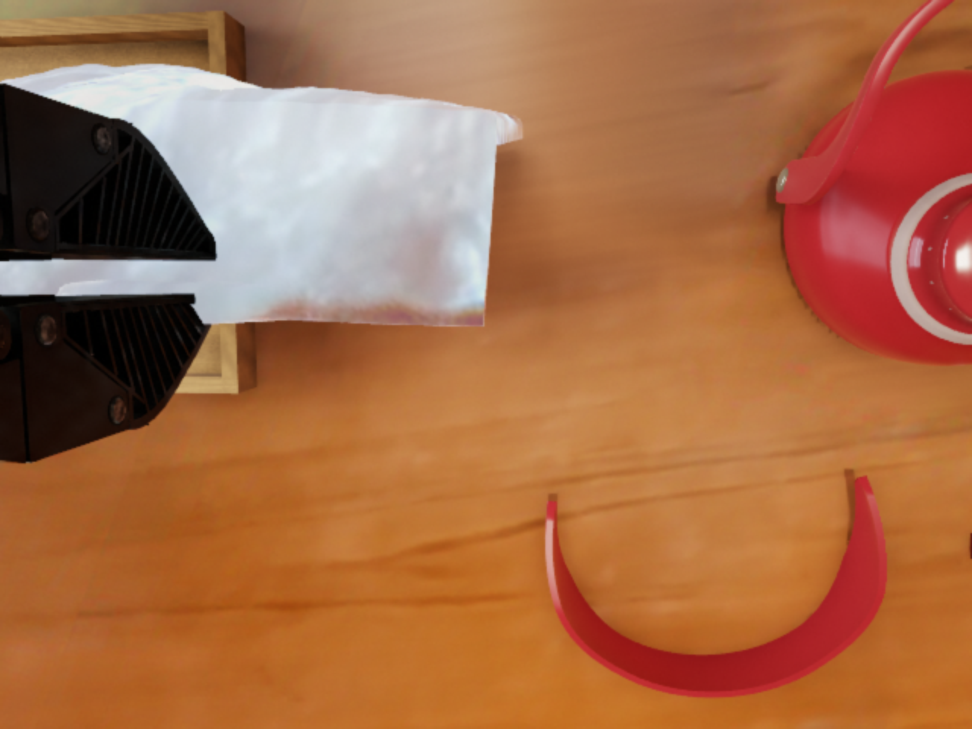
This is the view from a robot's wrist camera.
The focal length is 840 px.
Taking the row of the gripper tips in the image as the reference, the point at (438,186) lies above it.
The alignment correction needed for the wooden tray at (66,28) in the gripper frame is 149 mm left and 123 mm up.
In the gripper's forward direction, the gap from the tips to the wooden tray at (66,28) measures 205 mm.
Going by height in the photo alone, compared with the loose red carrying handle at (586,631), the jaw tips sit higher.
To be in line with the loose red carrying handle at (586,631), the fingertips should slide 101 mm right.
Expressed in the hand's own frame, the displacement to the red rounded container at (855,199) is 208 mm right, 37 mm up and 176 mm forward.
